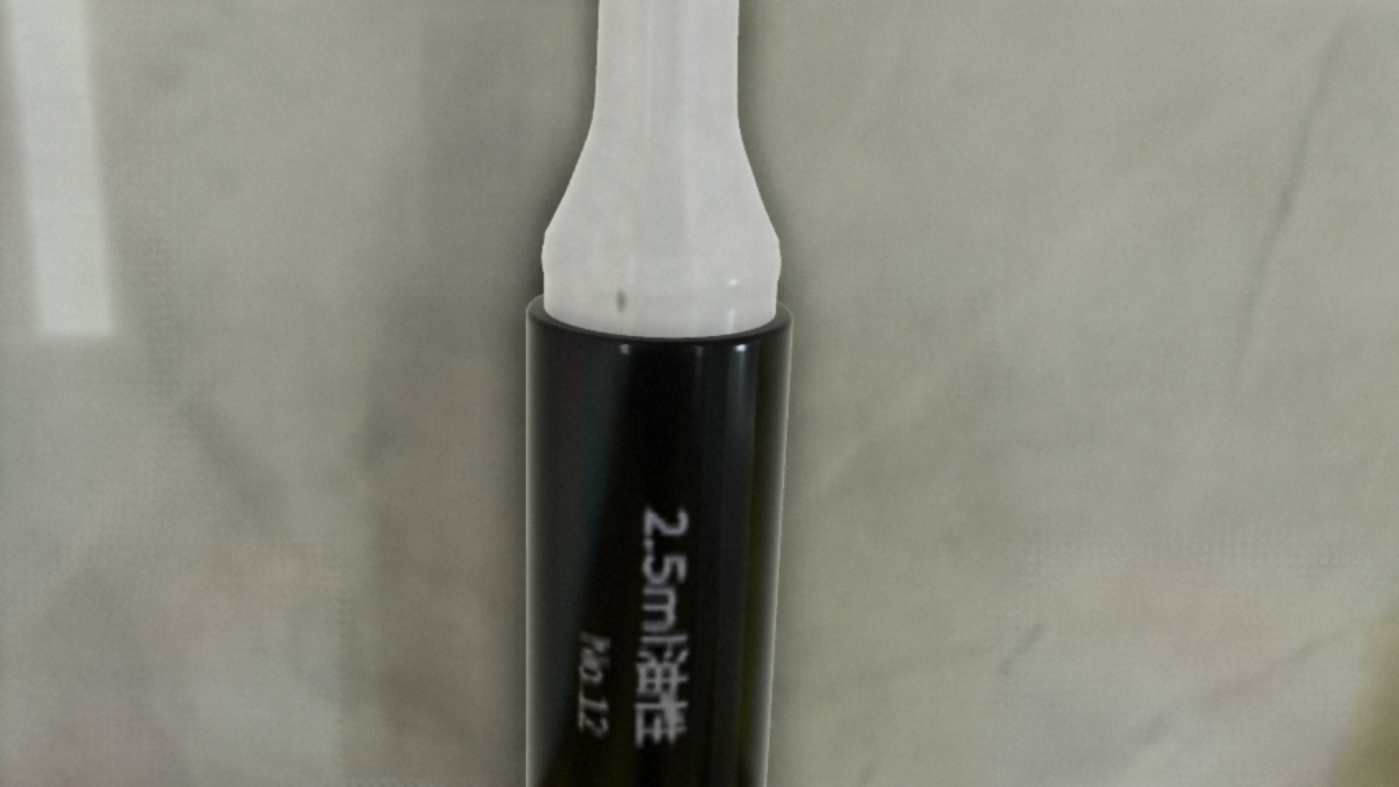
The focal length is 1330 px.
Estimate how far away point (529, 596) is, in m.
0.076
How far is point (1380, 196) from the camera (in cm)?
8.9
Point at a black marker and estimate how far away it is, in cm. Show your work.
Location: (653, 633)
Endpoints: (526, 393), (788, 393)
Apparent size = 788 − 526 = 262 px
Physical size ≈ 1.4 cm
Distance = focal length × physical size ÷ apparent size = 1330 × 1.4 ÷ 262 = 7.1 cm
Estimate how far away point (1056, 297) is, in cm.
9.1
